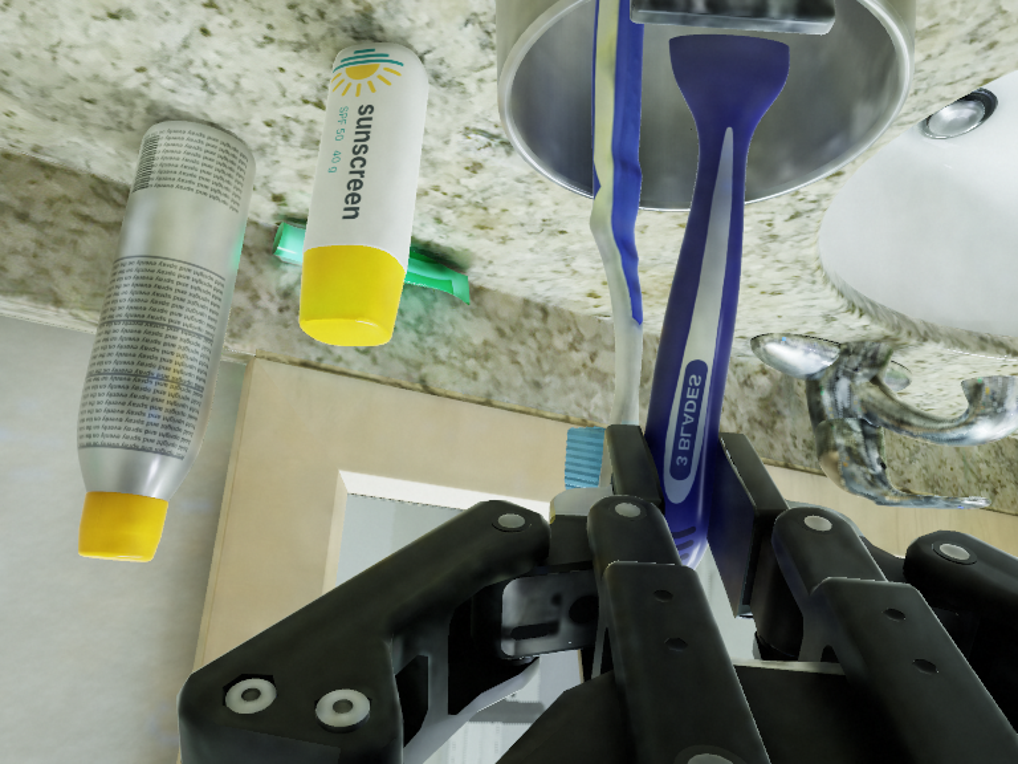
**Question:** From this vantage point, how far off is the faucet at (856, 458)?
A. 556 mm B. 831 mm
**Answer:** A

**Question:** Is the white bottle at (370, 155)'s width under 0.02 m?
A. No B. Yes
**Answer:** A

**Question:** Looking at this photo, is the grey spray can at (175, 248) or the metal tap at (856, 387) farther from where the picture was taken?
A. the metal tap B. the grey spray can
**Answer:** A

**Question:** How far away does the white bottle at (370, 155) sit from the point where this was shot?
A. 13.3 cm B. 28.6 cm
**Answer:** B

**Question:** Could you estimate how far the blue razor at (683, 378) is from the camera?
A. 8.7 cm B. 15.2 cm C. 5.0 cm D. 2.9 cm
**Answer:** B

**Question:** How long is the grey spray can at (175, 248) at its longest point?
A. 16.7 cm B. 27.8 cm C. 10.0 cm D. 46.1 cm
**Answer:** A

